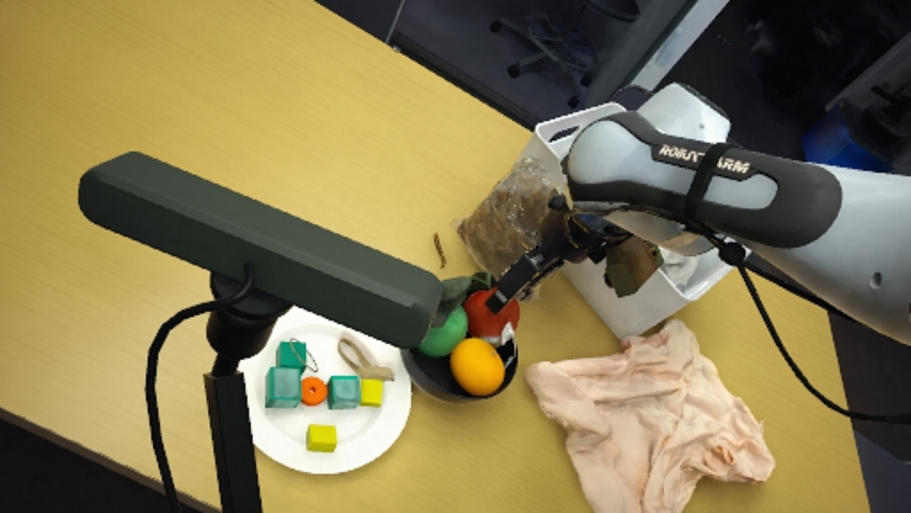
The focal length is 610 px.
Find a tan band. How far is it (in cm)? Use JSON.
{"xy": [383, 374], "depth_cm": 78.9}
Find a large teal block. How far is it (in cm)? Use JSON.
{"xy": [276, 390], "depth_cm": 70.4}
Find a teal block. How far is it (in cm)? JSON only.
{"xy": [344, 398], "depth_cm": 73.7}
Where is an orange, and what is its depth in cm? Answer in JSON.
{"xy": [467, 364], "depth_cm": 78.0}
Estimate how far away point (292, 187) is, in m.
0.930
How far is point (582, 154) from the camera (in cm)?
55.9
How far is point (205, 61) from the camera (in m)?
1.006
